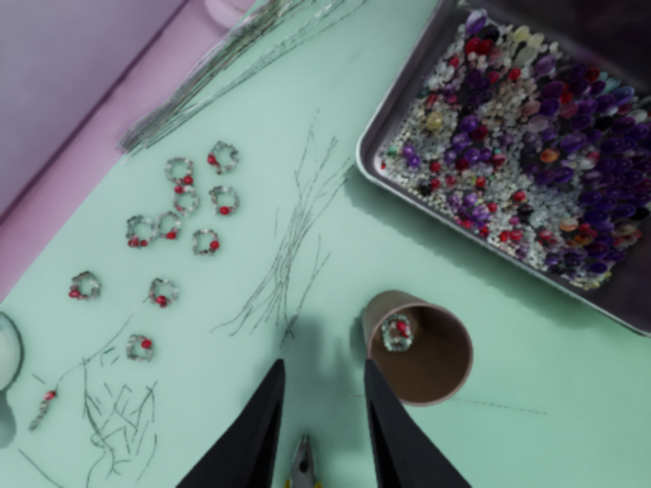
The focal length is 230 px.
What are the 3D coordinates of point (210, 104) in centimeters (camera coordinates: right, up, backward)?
(-10.5, 12.6, -20.5)

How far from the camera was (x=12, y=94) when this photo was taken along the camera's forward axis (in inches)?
6.37

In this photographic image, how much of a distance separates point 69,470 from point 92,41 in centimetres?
38.4

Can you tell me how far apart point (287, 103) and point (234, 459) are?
0.233 metres

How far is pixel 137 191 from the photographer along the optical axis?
0.209 meters

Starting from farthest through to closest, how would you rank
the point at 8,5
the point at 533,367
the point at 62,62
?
the point at 533,367 > the point at 62,62 > the point at 8,5

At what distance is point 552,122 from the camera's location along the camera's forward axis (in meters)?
0.191

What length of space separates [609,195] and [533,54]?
0.437 feet

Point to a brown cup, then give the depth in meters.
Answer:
[446, 371], 0.152 meters

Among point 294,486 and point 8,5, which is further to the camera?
point 294,486

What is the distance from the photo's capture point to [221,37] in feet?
0.667

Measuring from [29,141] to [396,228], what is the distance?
31.7 centimetres

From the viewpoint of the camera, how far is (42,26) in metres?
0.151

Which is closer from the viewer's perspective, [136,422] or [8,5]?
[8,5]

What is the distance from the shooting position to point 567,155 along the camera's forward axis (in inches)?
7.74

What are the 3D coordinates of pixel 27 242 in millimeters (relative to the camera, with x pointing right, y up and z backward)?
(-282, 2, -213)

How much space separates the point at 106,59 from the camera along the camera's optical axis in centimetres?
18.7

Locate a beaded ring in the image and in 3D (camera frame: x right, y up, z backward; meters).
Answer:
(151, 296), at (-0.158, -0.048, -0.206)

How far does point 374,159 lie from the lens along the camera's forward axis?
0.201 m

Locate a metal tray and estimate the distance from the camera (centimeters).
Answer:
(595, 28), 17.2 centimeters
